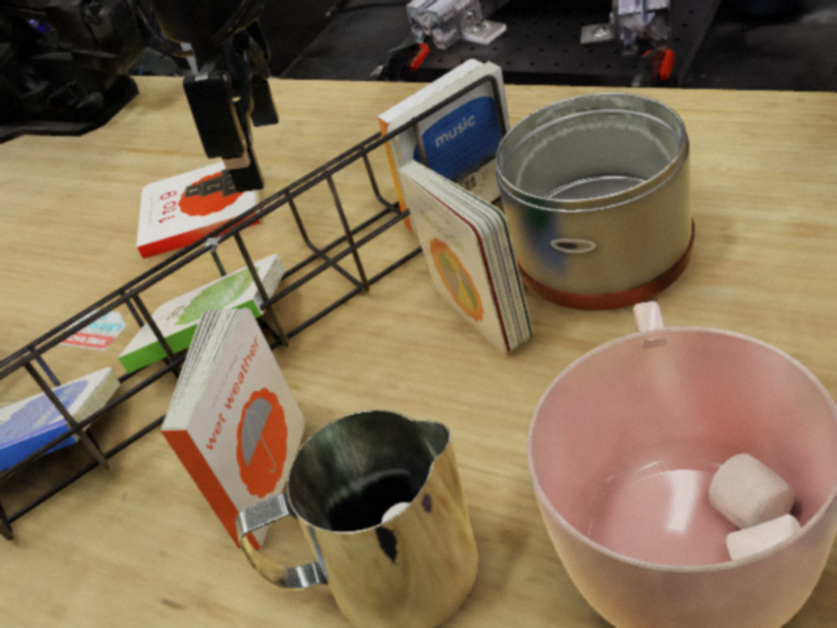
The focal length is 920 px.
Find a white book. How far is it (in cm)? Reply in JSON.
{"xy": [242, 406], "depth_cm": 48.4}
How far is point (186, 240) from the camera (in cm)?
73.1
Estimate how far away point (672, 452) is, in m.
0.466
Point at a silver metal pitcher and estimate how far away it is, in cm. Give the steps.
Location: (433, 580)
Edge pixels: (244, 553), (465, 503)
Size in the image = √((465 - 244)² + (553 - 503)²) = 227 px
Actual size ≈ 10.6 cm
Depth = focal length · actual size / size in the image = 920 · 10.6 / 227 = 43.0 cm
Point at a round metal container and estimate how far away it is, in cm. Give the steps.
Location: (628, 181)
Edge pixels: (588, 94), (601, 309)
Size in the image = √((601 - 588)² + (309 - 94)²) = 215 px
Actual size ≈ 14.2 cm
Depth = focal length · actual size / size in the image = 920 · 14.2 / 215 = 60.8 cm
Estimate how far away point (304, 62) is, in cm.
103.5
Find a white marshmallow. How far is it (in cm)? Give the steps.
Location: (746, 489)
Edge pixels: (730, 520), (770, 469)
Size in the image = √((770 - 730)² + (520 - 469)²) = 65 px
Actual size ≈ 3.0 cm
Depth = focal length · actual size / size in the image = 920 · 3.0 / 65 = 42.5 cm
